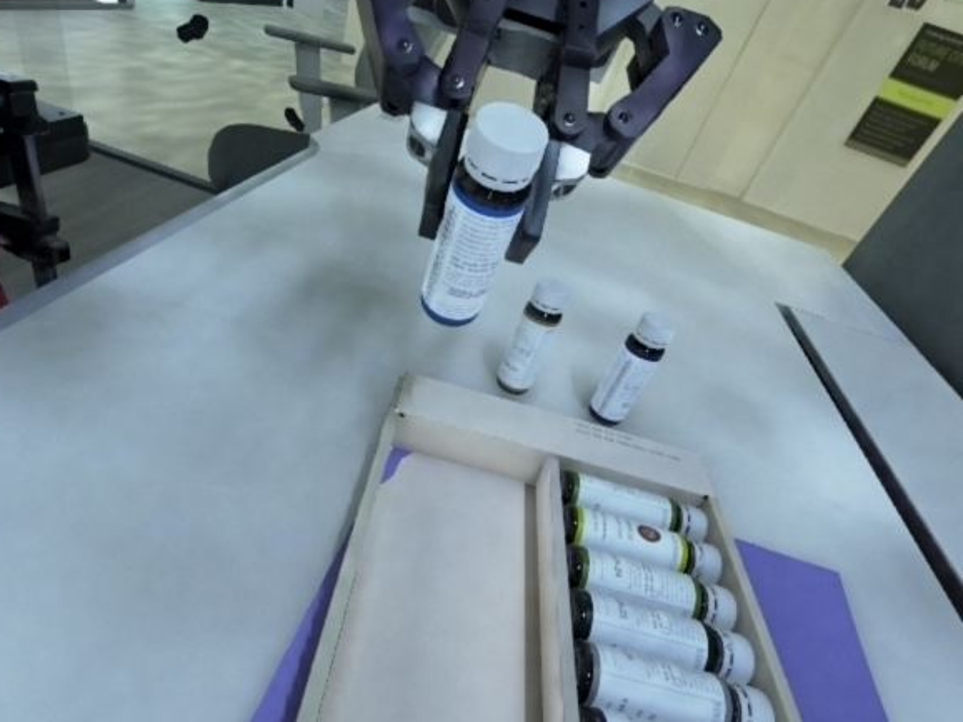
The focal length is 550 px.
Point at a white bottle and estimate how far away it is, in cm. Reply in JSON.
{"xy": [455, 294], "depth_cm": 19.4}
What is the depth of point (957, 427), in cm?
50.4
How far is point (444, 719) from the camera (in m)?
0.202
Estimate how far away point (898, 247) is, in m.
0.771
